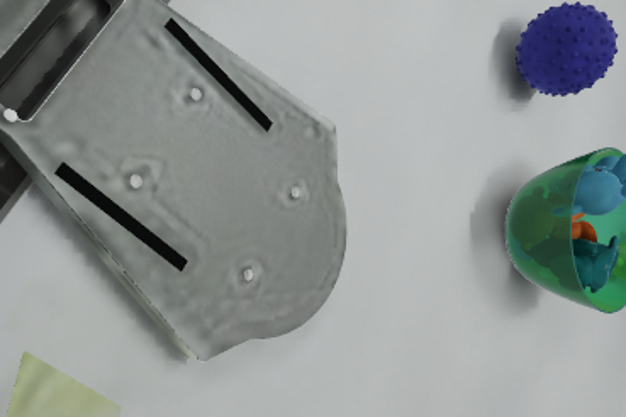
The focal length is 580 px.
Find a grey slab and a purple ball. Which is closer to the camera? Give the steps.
Grey slab: pixel (168, 102), depth ≈ 34.9 cm
Purple ball: pixel (584, 51), depth ≈ 52.3 cm
Comparison: 34.9 < 52.3
Answer: grey slab
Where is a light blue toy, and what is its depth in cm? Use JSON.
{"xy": [599, 182], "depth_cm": 48.4}
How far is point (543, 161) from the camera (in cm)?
62.2
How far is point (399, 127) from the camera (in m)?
0.495
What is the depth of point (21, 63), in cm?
32.2
